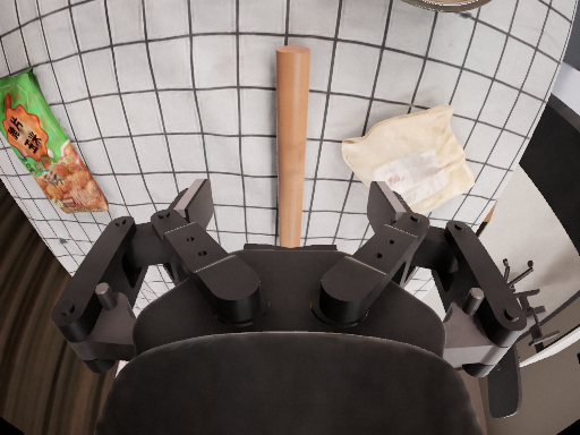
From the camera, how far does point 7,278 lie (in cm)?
30.4

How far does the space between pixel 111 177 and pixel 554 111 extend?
67.6 centimetres

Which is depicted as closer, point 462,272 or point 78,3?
point 462,272

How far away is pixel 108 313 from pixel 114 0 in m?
0.235

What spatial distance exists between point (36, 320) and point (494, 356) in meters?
0.612

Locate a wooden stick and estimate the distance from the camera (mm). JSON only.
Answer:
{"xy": [291, 172], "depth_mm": 253}

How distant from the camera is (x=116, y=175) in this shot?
280mm

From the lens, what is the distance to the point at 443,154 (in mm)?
237

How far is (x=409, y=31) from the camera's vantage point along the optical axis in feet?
0.579

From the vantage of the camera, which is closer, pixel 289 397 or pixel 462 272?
pixel 289 397

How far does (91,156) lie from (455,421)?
35.1 centimetres

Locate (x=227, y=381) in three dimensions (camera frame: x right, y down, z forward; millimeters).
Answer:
(-7, 17, 26)

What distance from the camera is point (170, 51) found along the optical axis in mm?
189

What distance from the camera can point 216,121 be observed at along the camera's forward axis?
9.56 inches

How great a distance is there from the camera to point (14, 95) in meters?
0.175

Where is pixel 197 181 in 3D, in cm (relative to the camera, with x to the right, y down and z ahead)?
(-4.7, -1.8, 13.9)

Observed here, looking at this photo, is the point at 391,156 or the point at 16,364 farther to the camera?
the point at 16,364

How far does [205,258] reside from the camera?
2.99 inches

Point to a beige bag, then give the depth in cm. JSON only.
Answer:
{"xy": [384, 154], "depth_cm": 23.5}
